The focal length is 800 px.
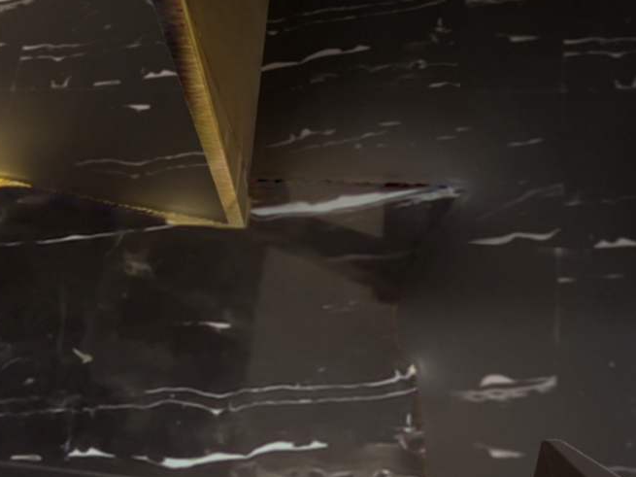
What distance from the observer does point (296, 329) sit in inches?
30.54

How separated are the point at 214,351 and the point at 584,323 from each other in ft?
1.141

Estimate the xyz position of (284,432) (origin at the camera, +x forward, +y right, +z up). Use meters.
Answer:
(0.740, -0.031, -0.182)

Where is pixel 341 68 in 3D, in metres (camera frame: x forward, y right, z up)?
(0.879, 0.025, 0.183)

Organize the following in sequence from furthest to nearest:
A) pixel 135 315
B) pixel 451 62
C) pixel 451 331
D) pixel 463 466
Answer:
pixel 451 62
pixel 135 315
pixel 451 331
pixel 463 466

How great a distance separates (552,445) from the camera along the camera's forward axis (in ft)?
0.403

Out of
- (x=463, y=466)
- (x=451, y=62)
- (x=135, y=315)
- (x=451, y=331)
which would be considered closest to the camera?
(x=463, y=466)

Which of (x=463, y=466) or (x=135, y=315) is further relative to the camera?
(x=135, y=315)

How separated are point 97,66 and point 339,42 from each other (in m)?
0.283

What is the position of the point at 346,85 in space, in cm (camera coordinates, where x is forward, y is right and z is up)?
(87.0, 3.0, 16.4)

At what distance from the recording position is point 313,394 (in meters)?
0.749

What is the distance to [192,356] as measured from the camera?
0.781m

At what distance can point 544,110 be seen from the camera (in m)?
0.824

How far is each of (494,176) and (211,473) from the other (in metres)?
0.399

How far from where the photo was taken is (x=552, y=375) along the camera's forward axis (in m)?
0.725

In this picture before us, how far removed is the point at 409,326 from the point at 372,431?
0.346 ft

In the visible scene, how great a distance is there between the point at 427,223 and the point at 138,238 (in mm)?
301

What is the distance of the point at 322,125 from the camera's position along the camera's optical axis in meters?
0.856

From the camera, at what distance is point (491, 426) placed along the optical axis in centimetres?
71.6

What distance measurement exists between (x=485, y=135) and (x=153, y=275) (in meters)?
0.367

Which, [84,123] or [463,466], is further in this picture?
[84,123]

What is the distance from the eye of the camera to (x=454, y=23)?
2.880 feet

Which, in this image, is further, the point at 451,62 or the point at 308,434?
the point at 451,62
